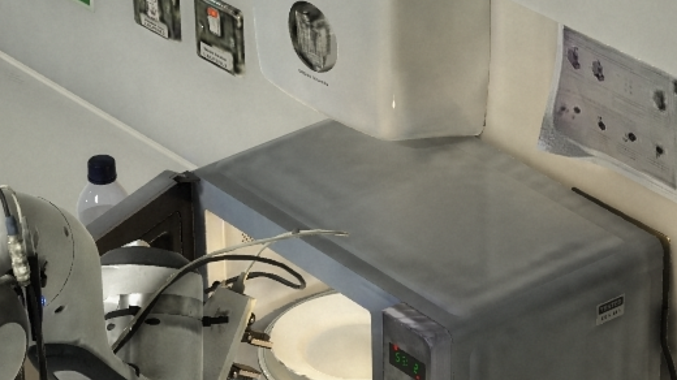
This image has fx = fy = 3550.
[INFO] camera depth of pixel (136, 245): 350 centimeters
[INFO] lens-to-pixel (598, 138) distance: 361 centimeters
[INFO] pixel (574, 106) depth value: 362 centimeters
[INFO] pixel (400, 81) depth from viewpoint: 366 centimeters
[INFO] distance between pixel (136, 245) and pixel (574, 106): 48 centimeters
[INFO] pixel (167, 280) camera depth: 331 centimeters
